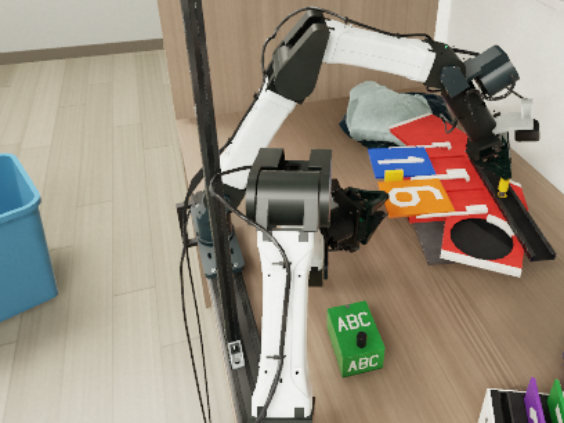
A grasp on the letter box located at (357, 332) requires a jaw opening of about 81 millimetres.
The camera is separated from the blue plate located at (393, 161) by 1120 millimetres.
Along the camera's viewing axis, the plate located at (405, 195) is 1021 millimetres out.
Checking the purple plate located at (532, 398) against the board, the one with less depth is the purple plate.
